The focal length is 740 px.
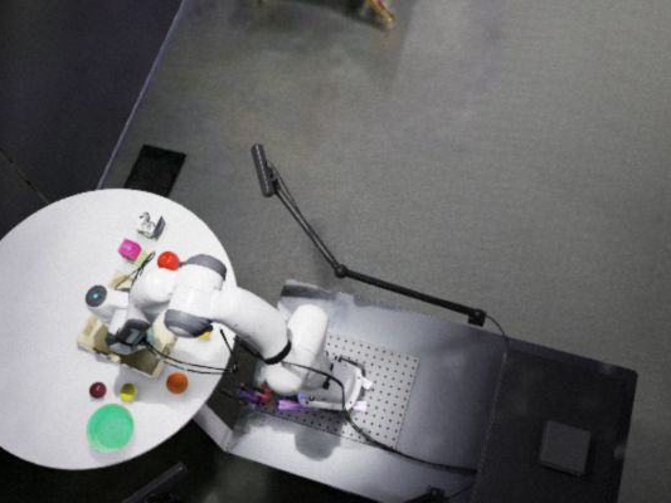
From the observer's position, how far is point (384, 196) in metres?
3.468

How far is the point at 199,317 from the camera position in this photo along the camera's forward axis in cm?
178.8

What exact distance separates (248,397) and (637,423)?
5.371 ft

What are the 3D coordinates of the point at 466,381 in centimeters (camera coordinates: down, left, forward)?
(40.5, -40.7, 231.8)

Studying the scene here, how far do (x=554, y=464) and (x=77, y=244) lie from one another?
175.4 cm

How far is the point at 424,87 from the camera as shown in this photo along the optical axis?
368.8cm

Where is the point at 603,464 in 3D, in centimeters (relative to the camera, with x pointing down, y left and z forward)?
(60.1, -75.5, 210.8)

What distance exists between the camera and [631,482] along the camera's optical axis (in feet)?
9.509

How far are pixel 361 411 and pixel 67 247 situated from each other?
3.997 feet

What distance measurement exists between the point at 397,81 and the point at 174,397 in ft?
6.708

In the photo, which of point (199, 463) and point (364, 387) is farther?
point (199, 463)

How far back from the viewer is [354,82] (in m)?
3.734

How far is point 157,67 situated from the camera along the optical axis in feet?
12.701

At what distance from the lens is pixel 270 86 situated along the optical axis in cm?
376.6

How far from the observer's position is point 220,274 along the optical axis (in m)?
1.853

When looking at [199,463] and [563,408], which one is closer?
[563,408]

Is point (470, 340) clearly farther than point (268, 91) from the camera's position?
No
